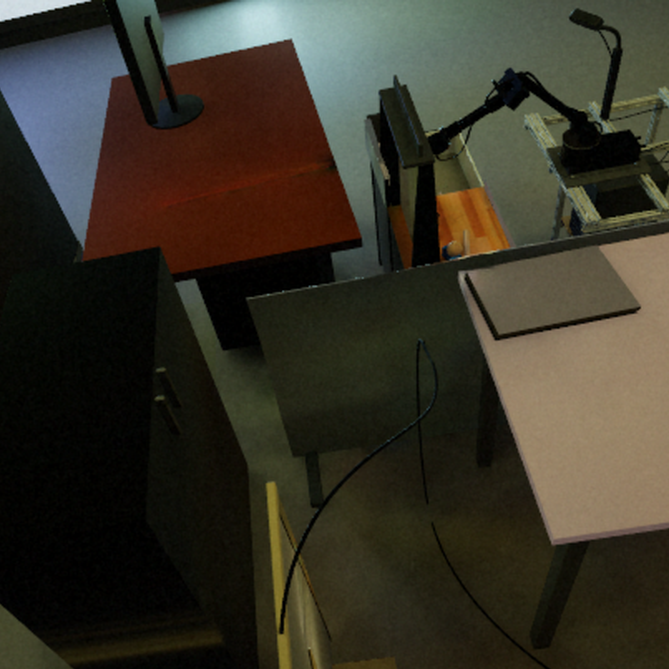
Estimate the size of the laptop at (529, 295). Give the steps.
Physical span ≈ 31.0 cm
Edge pixels: (478, 306), (620, 278)
Apparent span = √((620 - 478)² + (306 - 278)²) = 145 px
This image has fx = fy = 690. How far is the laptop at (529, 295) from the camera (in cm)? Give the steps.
Depth = focal length × physical span / apparent span = 690 × 31.0 / 145 = 147.5 cm
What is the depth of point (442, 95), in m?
3.386
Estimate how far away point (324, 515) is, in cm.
208.3
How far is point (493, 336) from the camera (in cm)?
147.8
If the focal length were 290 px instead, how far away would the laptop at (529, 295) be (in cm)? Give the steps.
Depth = focal length × physical span / apparent span = 290 × 31.0 / 145 = 62.0 cm
